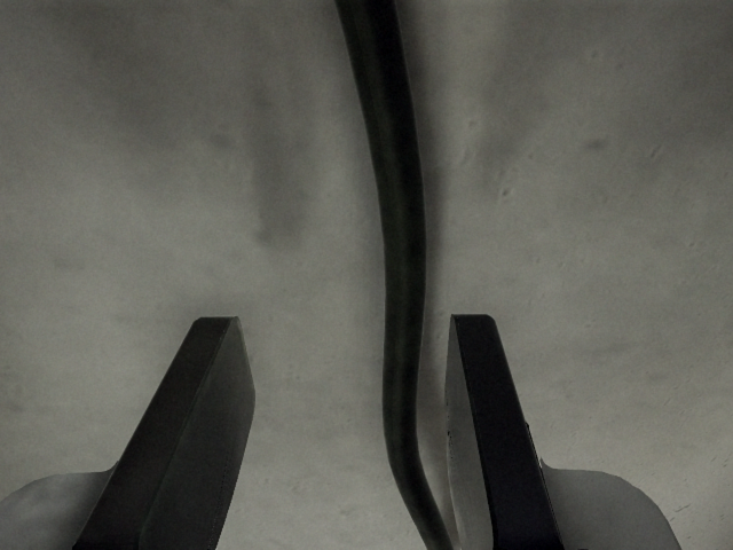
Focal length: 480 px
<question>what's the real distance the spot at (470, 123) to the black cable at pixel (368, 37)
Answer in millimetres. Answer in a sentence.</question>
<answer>The real-world distance between the spot at (470, 123) and the black cable at pixel (368, 37) is approximately 38 millimetres.</answer>
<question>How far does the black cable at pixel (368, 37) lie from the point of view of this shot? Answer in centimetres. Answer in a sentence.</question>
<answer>The black cable at pixel (368, 37) sits 6.3 centimetres from the camera.</answer>
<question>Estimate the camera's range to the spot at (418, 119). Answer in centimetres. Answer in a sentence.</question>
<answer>The spot at (418, 119) sits 9.2 centimetres from the camera.</answer>
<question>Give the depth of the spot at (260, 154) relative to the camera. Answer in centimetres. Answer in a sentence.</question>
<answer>The camera sees the spot at (260, 154) at a depth of 8.9 centimetres.</answer>
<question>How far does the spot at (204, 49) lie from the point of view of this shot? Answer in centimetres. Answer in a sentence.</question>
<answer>From the lens, the spot at (204, 49) is about 7.8 centimetres away.</answer>
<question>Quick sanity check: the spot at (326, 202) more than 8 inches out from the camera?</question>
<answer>no</answer>
